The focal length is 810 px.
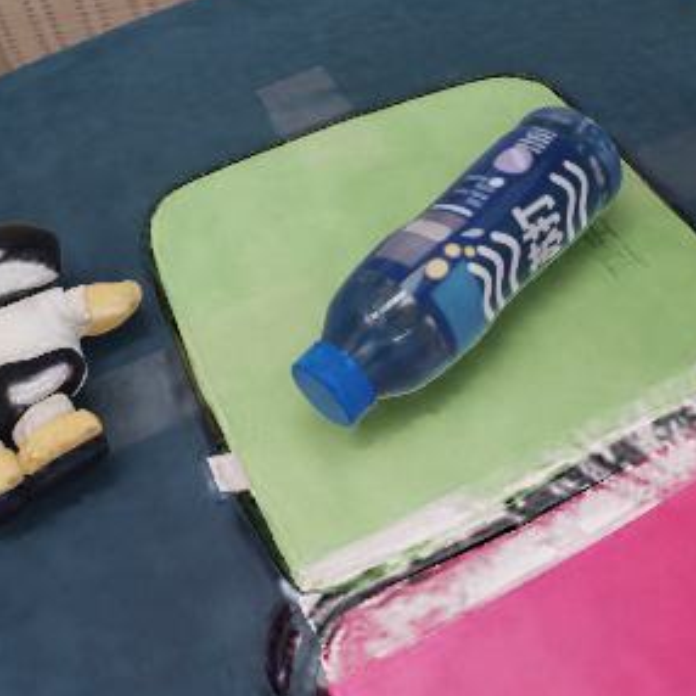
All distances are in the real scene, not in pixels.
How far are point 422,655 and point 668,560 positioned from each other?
0.118 m

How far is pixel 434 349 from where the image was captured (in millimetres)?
362

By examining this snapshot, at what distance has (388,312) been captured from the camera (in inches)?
13.99

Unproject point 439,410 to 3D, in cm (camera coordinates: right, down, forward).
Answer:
(4.5, 3.1, 39.6)

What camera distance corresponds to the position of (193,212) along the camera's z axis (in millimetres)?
502

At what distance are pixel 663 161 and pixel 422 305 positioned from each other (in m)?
0.232

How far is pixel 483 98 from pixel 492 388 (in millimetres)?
234

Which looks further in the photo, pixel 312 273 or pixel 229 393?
pixel 312 273

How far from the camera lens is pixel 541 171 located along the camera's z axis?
390 mm

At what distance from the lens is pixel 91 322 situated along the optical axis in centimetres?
42.9

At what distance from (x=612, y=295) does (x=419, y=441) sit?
136 mm

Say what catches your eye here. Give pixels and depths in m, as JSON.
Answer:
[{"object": "blue drink bottle", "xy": [492, 244], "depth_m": 0.375}]

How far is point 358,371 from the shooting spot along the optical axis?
0.356 meters

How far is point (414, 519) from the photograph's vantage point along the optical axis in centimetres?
36.4

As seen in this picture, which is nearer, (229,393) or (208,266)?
(229,393)

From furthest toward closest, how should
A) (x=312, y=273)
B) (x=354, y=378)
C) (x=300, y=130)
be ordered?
1. (x=300, y=130)
2. (x=312, y=273)
3. (x=354, y=378)

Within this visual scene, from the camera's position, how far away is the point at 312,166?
0.512 m

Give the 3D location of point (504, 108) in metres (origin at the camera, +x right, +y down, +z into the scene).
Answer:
(0.103, -0.163, 0.524)
